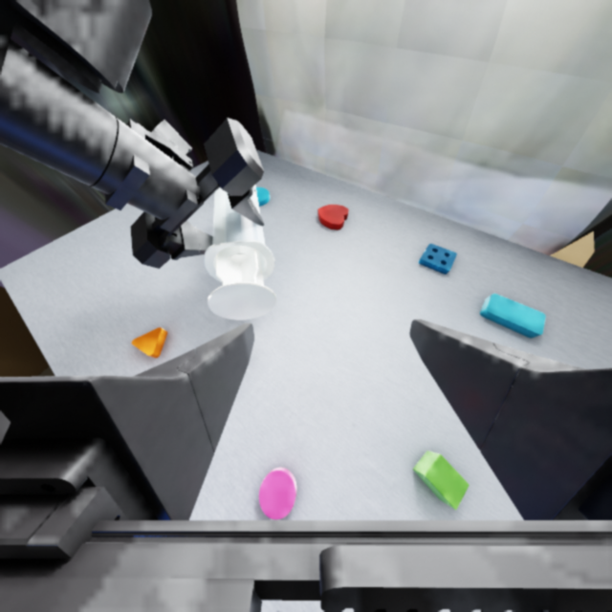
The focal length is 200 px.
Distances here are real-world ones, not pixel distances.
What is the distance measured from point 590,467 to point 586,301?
1.404ft

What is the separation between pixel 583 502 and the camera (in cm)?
4.8

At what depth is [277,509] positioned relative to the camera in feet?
0.591

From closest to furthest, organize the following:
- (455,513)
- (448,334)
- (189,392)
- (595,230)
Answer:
1. (189,392)
2. (448,334)
3. (455,513)
4. (595,230)

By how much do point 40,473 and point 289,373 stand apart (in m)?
0.227

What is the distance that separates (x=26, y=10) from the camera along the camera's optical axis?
103 mm

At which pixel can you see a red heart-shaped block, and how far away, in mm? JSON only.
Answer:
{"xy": [330, 221], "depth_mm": 376}

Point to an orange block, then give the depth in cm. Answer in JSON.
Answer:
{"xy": [154, 349], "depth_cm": 26.1}

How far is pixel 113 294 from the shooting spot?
1.068ft

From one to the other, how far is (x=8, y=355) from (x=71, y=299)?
114.5cm

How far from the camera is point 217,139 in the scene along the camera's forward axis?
18.3 cm

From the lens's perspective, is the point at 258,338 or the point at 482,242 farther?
the point at 482,242

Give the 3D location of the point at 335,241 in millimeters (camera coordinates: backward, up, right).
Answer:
(-369, 121, 55)

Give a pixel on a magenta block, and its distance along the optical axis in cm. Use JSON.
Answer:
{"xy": [282, 502], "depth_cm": 18.2}

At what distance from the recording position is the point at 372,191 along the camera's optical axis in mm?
443

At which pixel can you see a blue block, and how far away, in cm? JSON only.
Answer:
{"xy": [435, 257], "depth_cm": 32.6}

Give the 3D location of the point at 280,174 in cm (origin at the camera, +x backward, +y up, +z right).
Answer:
(-49.2, 32.9, -6.3)

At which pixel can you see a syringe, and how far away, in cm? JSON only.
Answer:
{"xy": [239, 300], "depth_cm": 21.4}

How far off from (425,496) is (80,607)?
10.32 inches

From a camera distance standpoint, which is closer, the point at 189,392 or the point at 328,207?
the point at 189,392

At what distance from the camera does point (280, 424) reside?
8.88 inches

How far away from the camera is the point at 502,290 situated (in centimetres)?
30.4

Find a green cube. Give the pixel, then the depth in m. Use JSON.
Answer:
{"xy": [451, 495], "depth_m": 0.172}
